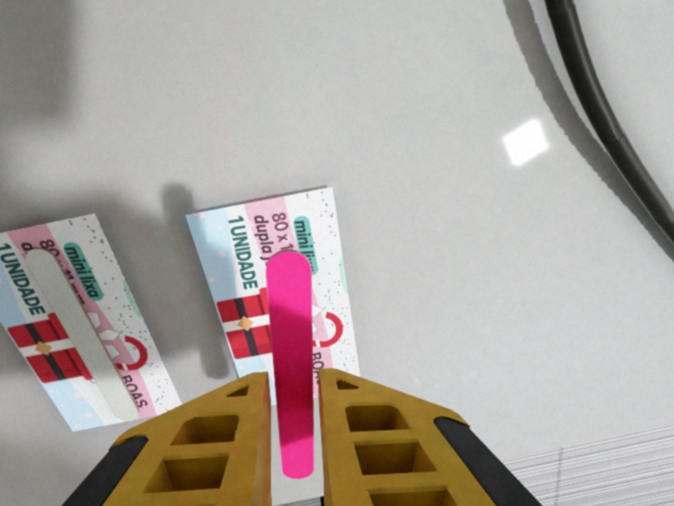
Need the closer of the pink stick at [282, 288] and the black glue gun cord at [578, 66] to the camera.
Of the black glue gun cord at [578, 66] and the pink stick at [282, 288], the one nearer the lens is the pink stick.
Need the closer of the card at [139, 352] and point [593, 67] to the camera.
Of point [593, 67] and the card at [139, 352], the one nearer the lens is point [593, 67].
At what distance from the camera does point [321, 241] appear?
Measured from the camera, point [321, 241] is 12 centimetres away.
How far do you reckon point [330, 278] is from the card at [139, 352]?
Measured point to point, point [330, 278] and the card at [139, 352] are 8 centimetres apart.
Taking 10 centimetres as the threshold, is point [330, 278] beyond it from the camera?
yes
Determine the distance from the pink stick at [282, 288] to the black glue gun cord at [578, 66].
The black glue gun cord at [578, 66] lies at a distance from the pink stick at [282, 288] of about 10 centimetres.
